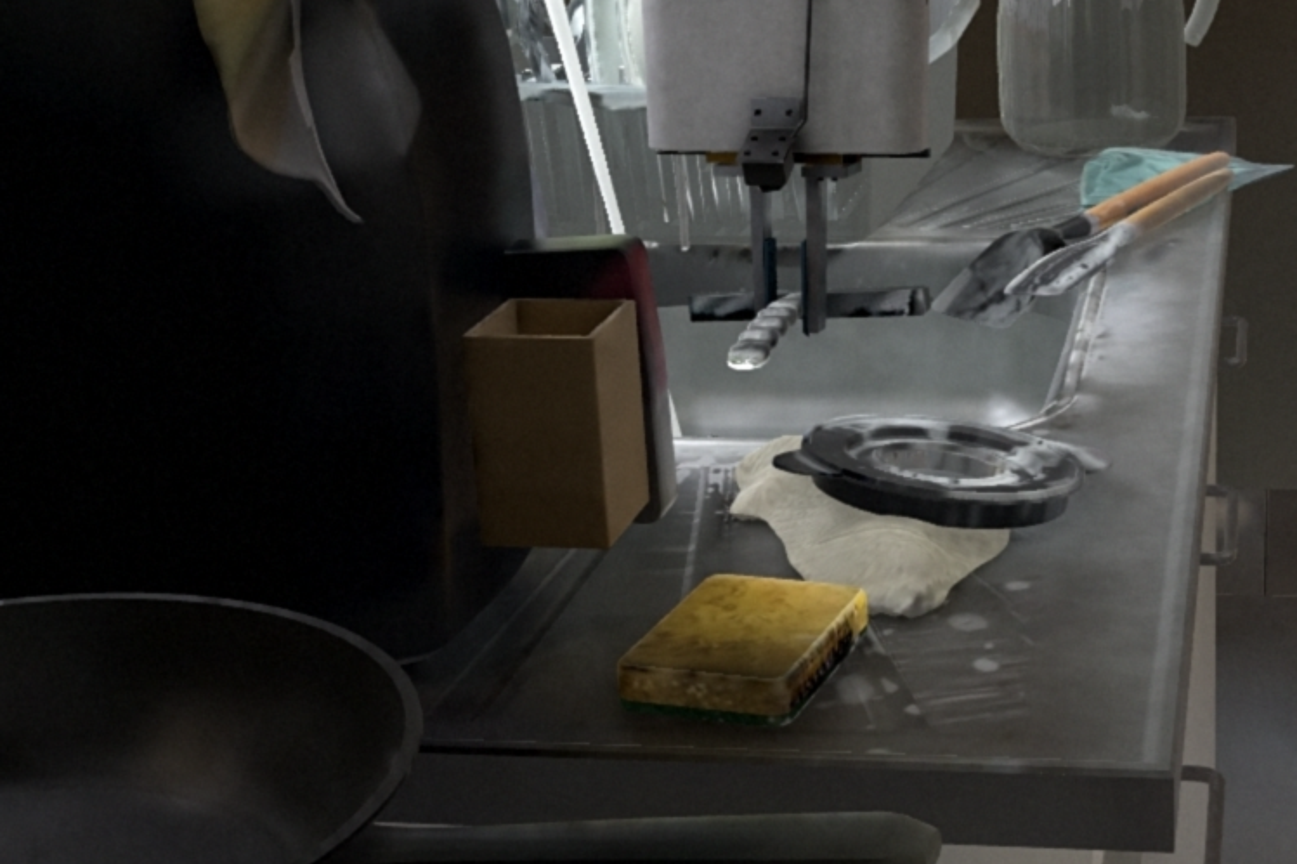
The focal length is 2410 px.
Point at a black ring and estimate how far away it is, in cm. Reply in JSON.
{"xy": [853, 460], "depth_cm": 110.3}
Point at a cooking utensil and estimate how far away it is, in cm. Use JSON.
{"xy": [1056, 266], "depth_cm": 154.0}
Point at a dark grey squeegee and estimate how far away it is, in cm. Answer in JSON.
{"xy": [774, 314], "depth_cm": 135.3}
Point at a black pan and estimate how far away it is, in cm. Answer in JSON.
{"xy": [200, 847], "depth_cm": 77.9}
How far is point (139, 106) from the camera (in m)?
0.87
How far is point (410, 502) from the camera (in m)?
0.94
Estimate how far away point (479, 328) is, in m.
0.95
